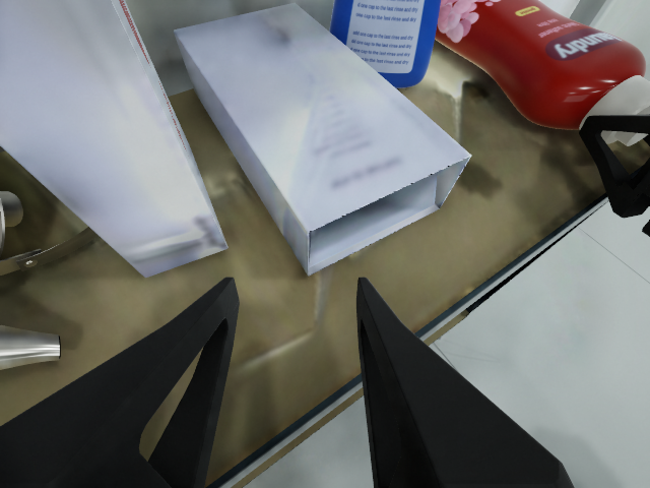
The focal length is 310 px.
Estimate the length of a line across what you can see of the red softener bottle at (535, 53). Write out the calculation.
True size ≈ 9.1 cm
Endpoints: (512, 103), (555, 11)
Size in the image = √((555 - 512)² + (103 - 11)²) = 102 px
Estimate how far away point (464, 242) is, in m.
0.212
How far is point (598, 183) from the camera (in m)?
0.244
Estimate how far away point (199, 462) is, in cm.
8.7
